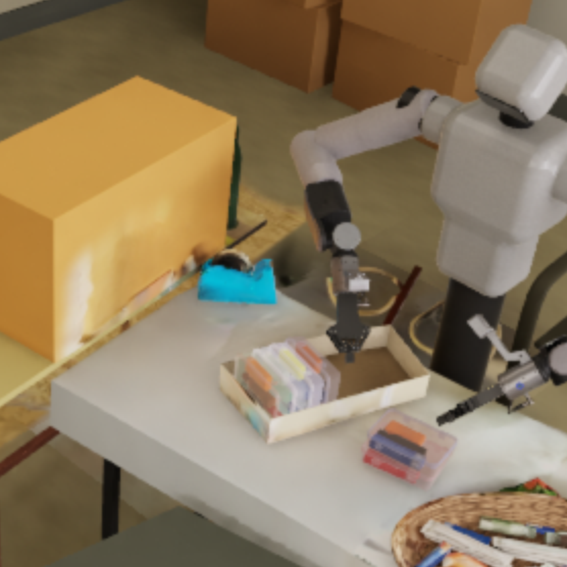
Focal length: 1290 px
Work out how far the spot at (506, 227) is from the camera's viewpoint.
about 2.67 m
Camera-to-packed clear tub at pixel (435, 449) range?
about 2.57 m
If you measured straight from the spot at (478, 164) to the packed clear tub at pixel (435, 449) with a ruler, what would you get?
about 0.59 m
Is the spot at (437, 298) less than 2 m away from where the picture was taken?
no
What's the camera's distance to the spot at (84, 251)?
about 2.69 m
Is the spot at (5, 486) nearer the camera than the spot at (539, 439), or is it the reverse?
the spot at (539, 439)
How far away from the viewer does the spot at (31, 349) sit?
about 2.79 m
